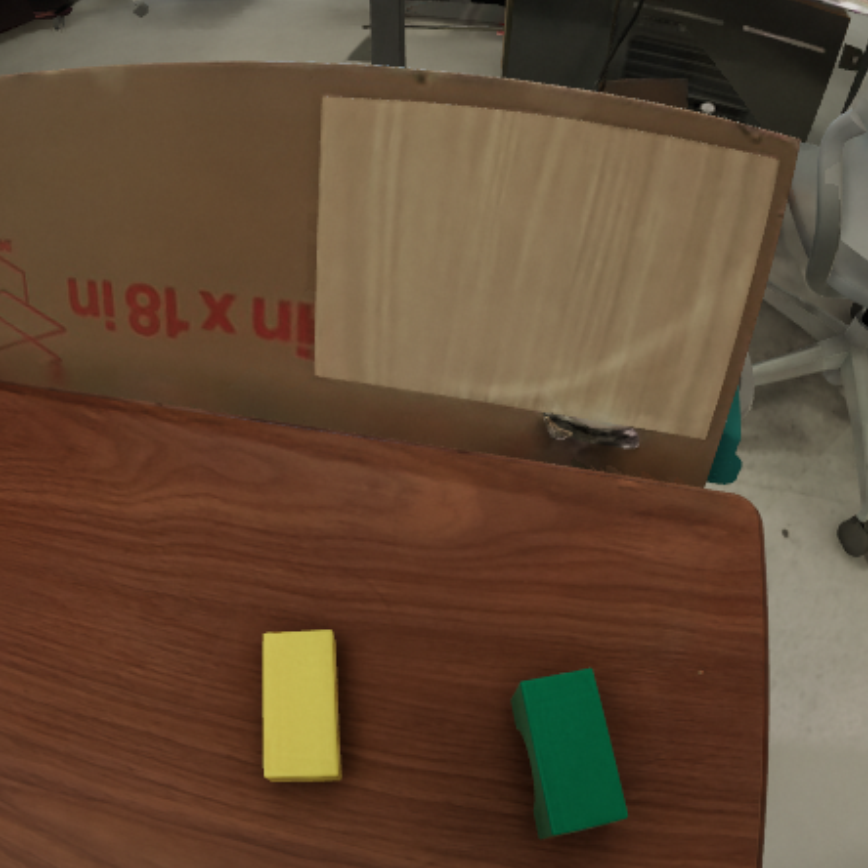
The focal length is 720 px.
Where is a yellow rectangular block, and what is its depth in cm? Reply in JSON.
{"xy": [303, 730], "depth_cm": 26.0}
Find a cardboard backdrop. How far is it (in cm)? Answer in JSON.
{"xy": [81, 225], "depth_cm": 37.0}
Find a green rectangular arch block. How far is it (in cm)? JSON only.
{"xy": [565, 775], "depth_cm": 23.6}
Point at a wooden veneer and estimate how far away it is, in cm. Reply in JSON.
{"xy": [650, 321], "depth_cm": 33.4}
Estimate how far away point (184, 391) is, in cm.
41.4
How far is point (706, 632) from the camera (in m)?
0.294
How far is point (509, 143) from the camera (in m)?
0.304
